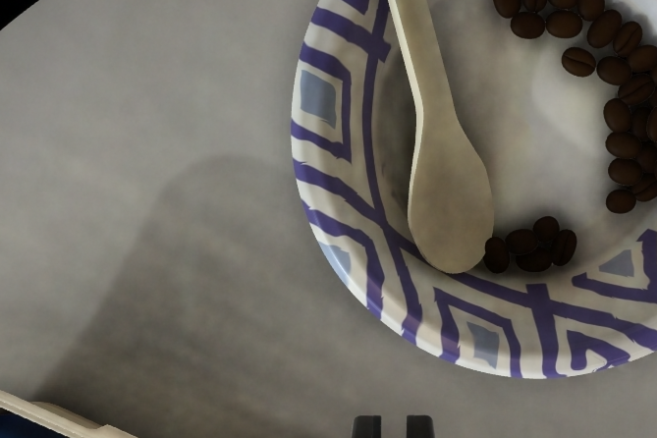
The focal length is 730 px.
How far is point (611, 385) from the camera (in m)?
0.261
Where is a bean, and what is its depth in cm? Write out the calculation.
Location: (568, 25)
Endpoints: (545, 24), (583, 24)
Span in pixels = 583 - 545 = 38 px
Real span: about 1.2 cm
Depth = focal length * real span / span in pixels = 730 * 1.2 / 38 = 23.1 cm
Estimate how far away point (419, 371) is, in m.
0.260
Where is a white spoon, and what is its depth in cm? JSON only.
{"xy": [449, 208], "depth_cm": 24.1}
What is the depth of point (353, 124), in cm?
22.0
